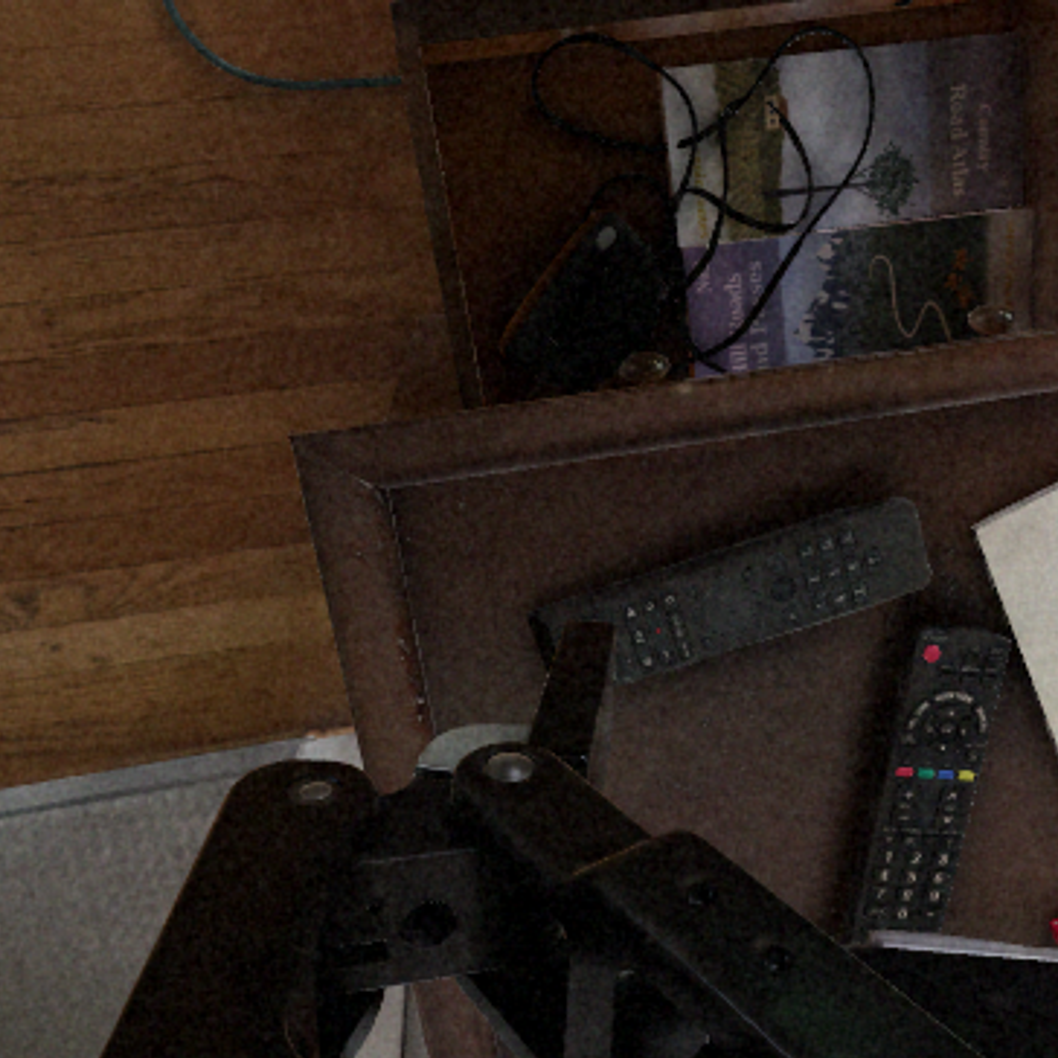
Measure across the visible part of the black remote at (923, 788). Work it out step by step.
True size ≈ 5.2 cm
Endpoints: (875, 777), (973, 801)
Size in pixels = √((973 − 875)² + (801 − 777)²) = 101 px
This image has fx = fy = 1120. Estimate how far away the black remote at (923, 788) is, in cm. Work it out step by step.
Distance from the camera = focal length × true size ÷ size in pixels = 1120 × 5.2 ÷ 101 = 57.7 cm
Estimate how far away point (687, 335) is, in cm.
67.4
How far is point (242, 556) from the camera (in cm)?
114.0
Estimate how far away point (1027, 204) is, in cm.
69.6
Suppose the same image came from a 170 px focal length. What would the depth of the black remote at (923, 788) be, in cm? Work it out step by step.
Distance from the camera = focal length × true size ÷ size in pixels = 170 × 5.2 ÷ 101 = 8.8 cm
